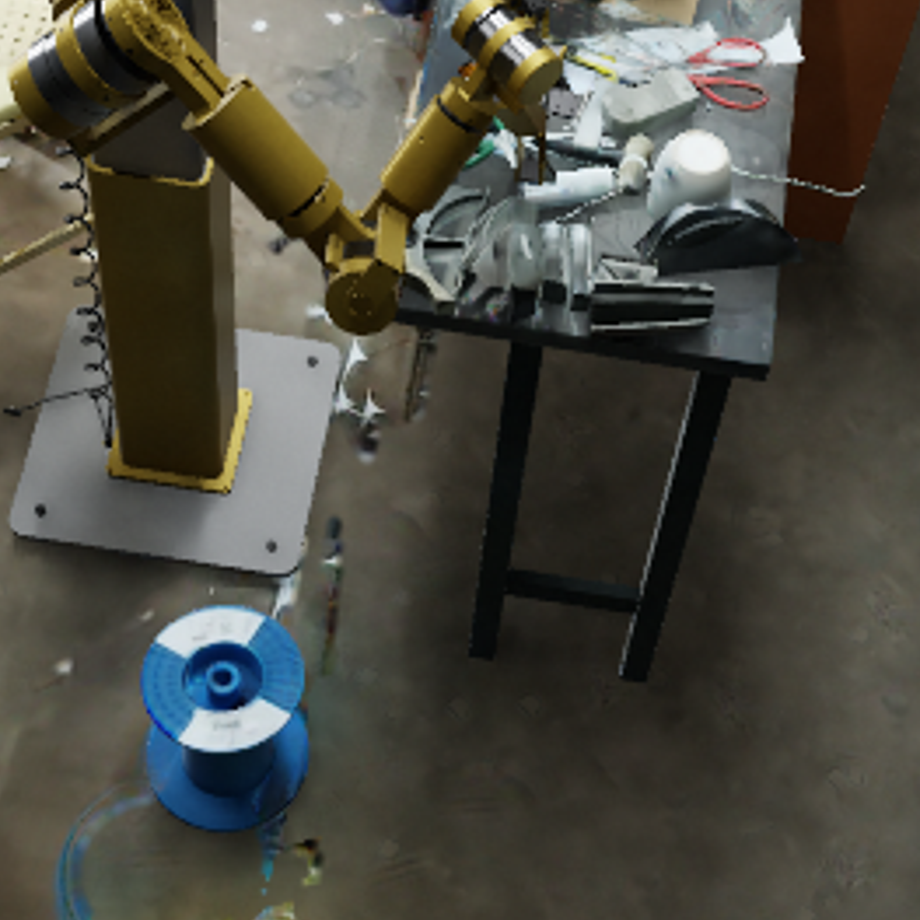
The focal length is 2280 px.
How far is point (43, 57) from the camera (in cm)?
220.7
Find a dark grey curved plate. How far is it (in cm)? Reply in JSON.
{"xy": [743, 239], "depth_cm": 276.6}
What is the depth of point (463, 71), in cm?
288.5
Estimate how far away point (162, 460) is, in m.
3.527
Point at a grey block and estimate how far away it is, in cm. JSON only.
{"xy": [617, 106], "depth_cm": 286.6}
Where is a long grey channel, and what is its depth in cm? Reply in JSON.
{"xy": [662, 309], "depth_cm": 271.7}
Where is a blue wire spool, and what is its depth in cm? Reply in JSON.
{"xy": [215, 715], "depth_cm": 311.4}
